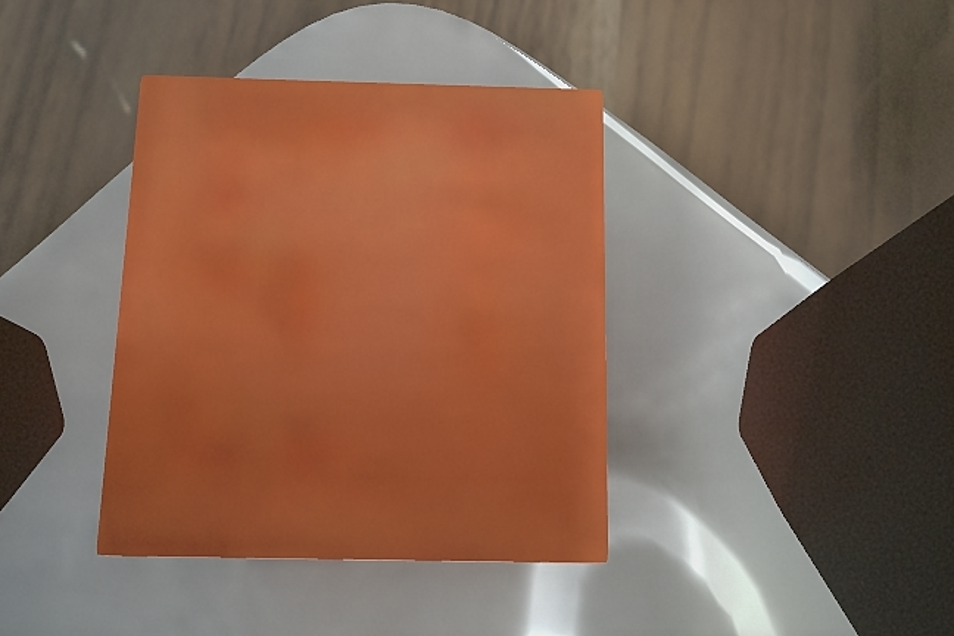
> Is the breadth of the orange cube smaller than 0.079m?
(a) No
(b) Yes
(b) Yes
